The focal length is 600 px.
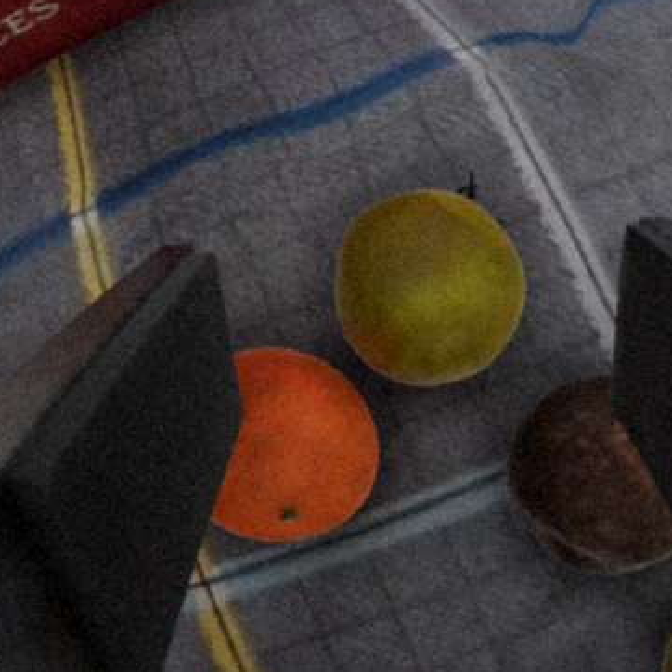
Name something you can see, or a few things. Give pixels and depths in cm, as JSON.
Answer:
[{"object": "green tomato", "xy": [459, 290], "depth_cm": 9.7}]

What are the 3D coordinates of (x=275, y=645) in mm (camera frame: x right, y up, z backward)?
(-15, -72, -127)

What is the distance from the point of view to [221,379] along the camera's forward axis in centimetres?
6.8

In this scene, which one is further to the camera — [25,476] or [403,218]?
[403,218]

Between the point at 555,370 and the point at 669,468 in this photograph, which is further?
the point at 555,370

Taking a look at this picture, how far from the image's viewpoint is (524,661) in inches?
4.75

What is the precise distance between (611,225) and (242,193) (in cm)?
9.1

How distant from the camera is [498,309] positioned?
99mm

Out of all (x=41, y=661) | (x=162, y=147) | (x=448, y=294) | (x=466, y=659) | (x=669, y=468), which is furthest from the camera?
(x=162, y=147)

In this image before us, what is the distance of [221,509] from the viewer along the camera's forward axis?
105 millimetres

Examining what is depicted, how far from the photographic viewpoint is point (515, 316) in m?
0.104

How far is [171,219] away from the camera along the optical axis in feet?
0.479

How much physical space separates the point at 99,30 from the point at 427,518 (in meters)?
0.164

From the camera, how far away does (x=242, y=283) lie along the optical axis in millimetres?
141

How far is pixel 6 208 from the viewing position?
0.508 ft

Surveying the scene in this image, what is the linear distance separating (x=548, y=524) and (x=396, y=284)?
0.049 meters

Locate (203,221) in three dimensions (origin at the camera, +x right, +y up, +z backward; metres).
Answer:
(-0.033, 0.028, -0.145)

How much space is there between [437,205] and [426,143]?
4.7 centimetres
